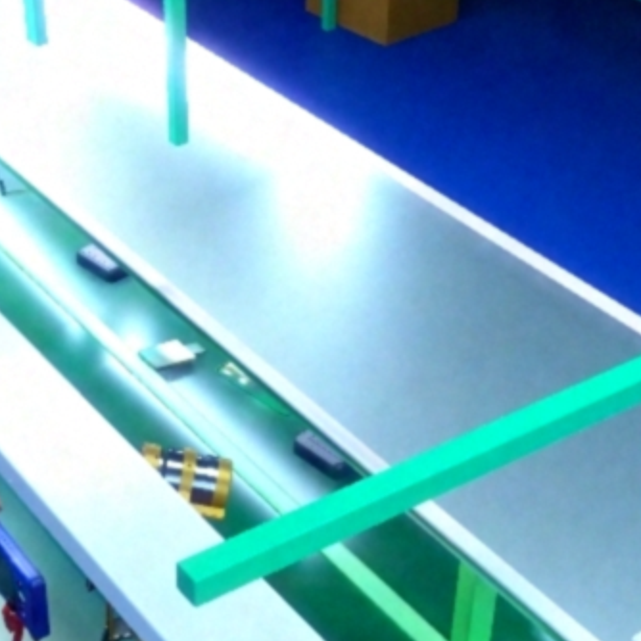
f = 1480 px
Looking at the point at (x=64, y=540) and the point at (x=417, y=607), the camera sits closer to the point at (x=64, y=540).
Looking at the point at (x=79, y=580) and the point at (x=388, y=411), the camera sits closer to the point at (x=388, y=411).
Looking at the point at (x=544, y=455) and the point at (x=217, y=237), the camera sits closer to the point at (x=544, y=455).
The 3D distance between the point at (x=79, y=580) and the point at (x=417, y=607) comes to 0.52 m.
The distance between the lens and the point at (x=265, y=352) is 1.87 m.
